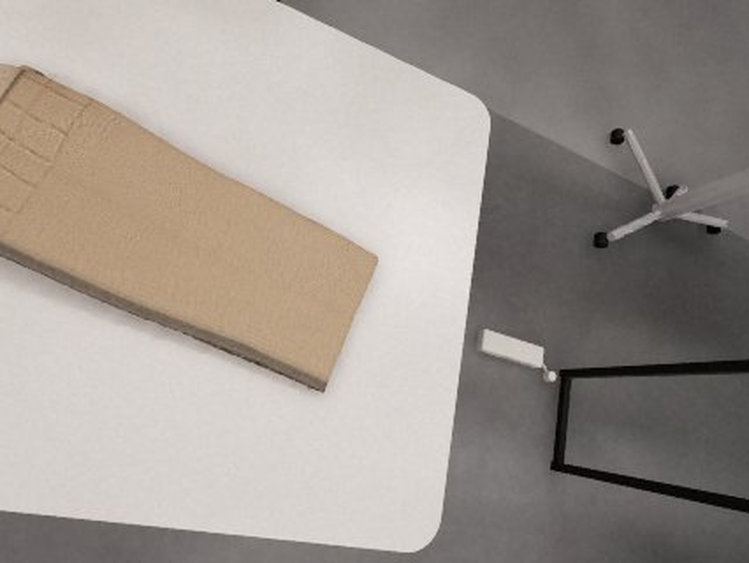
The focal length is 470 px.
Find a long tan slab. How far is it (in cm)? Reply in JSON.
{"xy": [210, 264], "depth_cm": 47.0}
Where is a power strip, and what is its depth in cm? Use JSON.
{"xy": [486, 342], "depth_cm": 149.8}
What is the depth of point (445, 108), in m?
0.658
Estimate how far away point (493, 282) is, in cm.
160.7
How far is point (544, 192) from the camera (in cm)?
178.7
